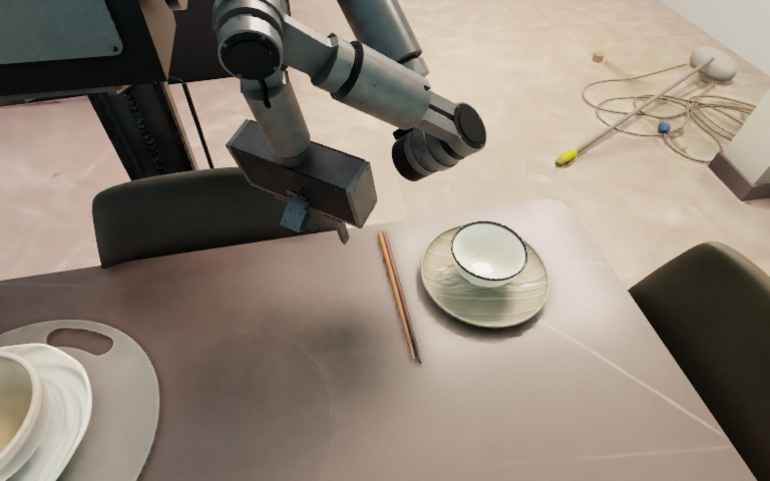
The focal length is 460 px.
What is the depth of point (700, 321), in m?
0.680
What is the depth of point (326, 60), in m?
0.432
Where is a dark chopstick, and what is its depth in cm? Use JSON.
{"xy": [391, 260], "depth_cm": 74.8}
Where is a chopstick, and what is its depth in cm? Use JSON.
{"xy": [379, 235], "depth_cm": 78.2}
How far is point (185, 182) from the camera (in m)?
0.726
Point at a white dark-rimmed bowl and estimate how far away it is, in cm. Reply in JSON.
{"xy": [475, 243], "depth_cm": 74.5}
